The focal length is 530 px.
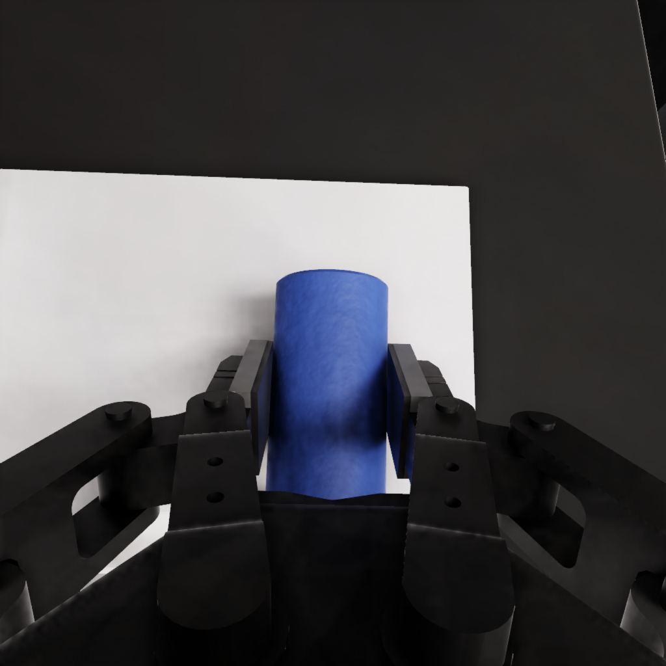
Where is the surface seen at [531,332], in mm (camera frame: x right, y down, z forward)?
(70, 0, 190)

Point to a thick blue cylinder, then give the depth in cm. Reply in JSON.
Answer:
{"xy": [350, 450], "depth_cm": 13.3}

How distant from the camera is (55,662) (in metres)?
0.058

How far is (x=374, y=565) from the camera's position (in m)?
0.072

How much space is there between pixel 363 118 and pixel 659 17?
408 mm

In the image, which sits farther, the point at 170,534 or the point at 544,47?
the point at 544,47

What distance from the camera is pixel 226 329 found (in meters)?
0.181

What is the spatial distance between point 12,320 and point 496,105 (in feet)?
0.635

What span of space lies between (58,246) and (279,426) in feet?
0.355

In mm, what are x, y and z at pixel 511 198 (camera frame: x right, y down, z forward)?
(67, -51, 201)

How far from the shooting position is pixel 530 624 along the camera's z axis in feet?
0.210

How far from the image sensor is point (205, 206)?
0.190 metres

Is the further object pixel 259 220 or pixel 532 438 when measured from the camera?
pixel 259 220

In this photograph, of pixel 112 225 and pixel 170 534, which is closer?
pixel 170 534

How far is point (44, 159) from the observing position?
0.198 meters

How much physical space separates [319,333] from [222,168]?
3.74 inches

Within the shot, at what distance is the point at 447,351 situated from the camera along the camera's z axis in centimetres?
18.1

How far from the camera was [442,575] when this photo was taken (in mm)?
60
